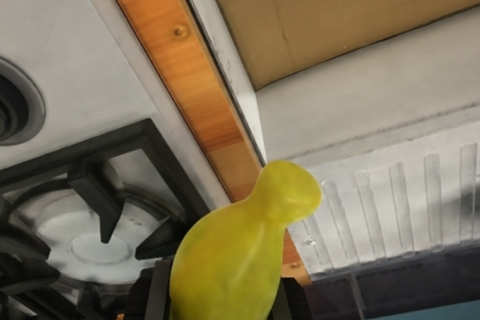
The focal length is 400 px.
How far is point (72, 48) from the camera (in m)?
0.152
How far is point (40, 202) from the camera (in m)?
0.212
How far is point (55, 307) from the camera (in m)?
0.270
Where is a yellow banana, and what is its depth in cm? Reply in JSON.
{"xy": [206, 269], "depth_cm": 9.9}
